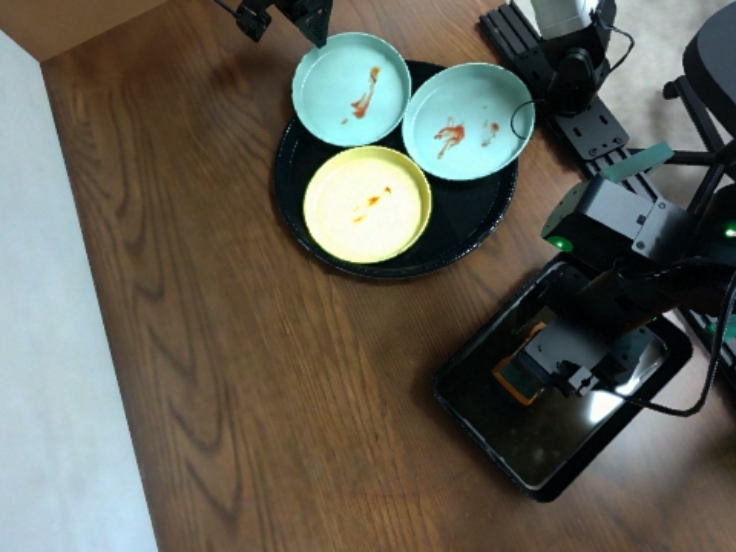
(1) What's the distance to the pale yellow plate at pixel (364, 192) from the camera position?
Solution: Around 649 mm.
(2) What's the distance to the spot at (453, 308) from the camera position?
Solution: Around 596 mm.
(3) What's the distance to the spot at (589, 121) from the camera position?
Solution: Around 620 mm.
